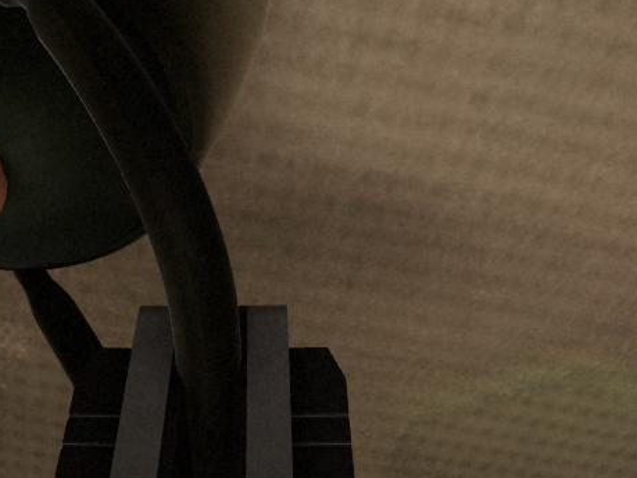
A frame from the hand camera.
Give me the range from the camera to the spot at pixel x=35, y=263. Measure in millimeters. Leave out the unit.
Answer: 186
How far from the spot at pixel x=39, y=466 is the spot at pixel x=35, y=263, in millimeters? Leave out the unit.
Answer: 231
Determine whether the spot at pixel x=117, y=243 or the spot at pixel x=479, y=303 is closer to the camera.
Answer: spot at pixel x=117, y=243
Is the spot at pixel x=36, y=156 less than 300 millimeters out from the lens? (yes/no)
Answer: Yes
Can you see whether the spot at pixel x=272, y=171 or the spot at pixel x=39, y=466 is farther from the camera?
Answer: spot at pixel x=39, y=466
For this image, determine the depth of the spot at pixel x=53, y=181. Measure in millimeters. Leave out the unit.
Answer: 167
